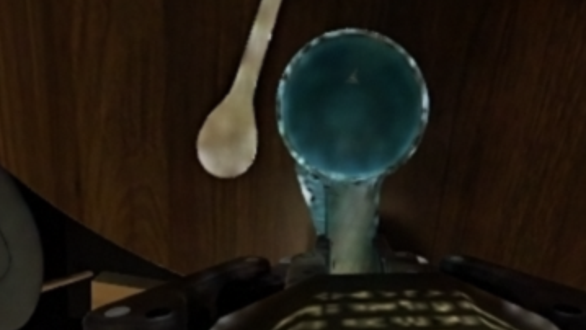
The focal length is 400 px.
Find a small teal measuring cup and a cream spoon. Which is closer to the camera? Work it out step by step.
Small teal measuring cup: pixel (372, 110), depth ≈ 19.5 cm
Cream spoon: pixel (230, 123), depth ≈ 26.3 cm
Comparison: 19.5 < 26.3
Closer: small teal measuring cup
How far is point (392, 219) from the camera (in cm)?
28.7
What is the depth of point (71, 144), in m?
0.27
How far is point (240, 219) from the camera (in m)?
0.29
